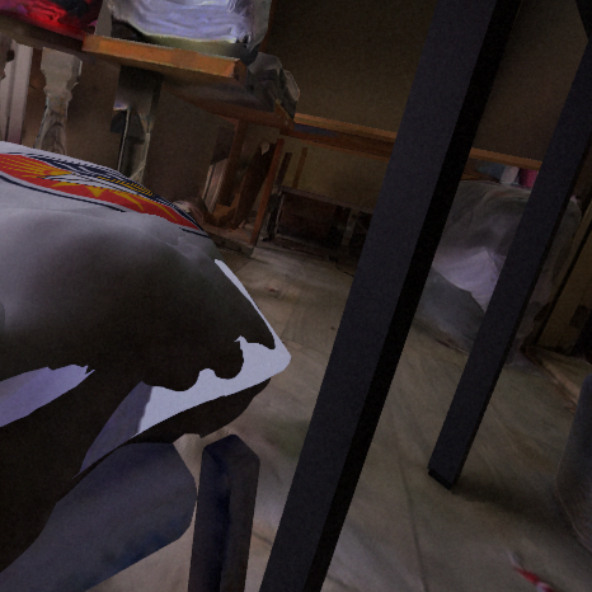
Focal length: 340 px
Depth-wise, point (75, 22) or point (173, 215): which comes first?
point (173, 215)
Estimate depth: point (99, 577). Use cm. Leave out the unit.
12.2
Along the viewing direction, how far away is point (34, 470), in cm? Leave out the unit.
6.6
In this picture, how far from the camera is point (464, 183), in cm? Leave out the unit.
153.4
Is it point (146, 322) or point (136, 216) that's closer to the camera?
point (146, 322)
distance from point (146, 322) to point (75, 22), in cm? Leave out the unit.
117.0
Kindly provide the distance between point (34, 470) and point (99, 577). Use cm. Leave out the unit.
7.9
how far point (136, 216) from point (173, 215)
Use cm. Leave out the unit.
3.4
